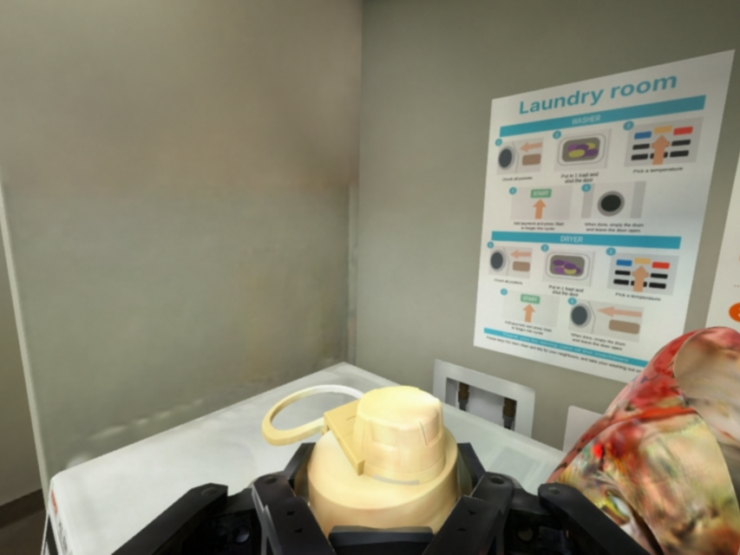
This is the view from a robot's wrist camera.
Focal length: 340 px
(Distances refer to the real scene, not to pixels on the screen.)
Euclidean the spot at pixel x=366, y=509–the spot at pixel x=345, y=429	0.041m
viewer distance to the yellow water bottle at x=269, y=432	0.198m
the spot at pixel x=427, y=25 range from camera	0.853m
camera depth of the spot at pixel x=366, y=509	0.123m
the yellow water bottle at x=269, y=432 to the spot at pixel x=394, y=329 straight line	0.855m
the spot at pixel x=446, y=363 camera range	0.924m
